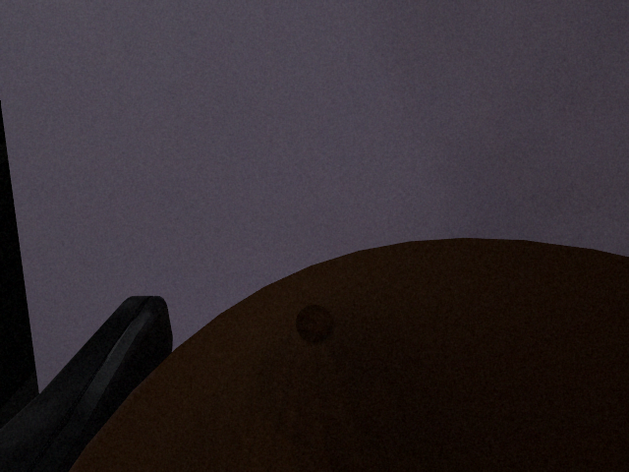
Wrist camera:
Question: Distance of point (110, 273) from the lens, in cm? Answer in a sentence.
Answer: The distance between the lens and point (110, 273) is 58 cm.

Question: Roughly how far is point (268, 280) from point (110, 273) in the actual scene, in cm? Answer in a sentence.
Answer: A straight line from point (268, 280) to point (110, 273) would be 20 cm long.

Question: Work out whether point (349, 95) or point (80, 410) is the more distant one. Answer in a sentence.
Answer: Depth comparison of point (349, 95) and point (80, 410): the farther is point (349, 95).

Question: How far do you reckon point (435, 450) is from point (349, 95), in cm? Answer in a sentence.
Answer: The Euclidean distance from point (435, 450) to point (349, 95) measures 39 cm.

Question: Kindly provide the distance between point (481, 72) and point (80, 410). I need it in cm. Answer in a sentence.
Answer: The 3D distance between point (481, 72) and point (80, 410) comes to 40 cm.

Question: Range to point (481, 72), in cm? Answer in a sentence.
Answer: Looking through the camera, point (481, 72) is about 39 cm away.

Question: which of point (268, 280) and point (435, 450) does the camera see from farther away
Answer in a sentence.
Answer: Out of point (268, 280) and point (435, 450), the one further from the camera is point (268, 280).

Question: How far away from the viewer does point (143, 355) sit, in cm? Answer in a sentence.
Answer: Point (143, 355) has a depth from the camera of 8 cm.

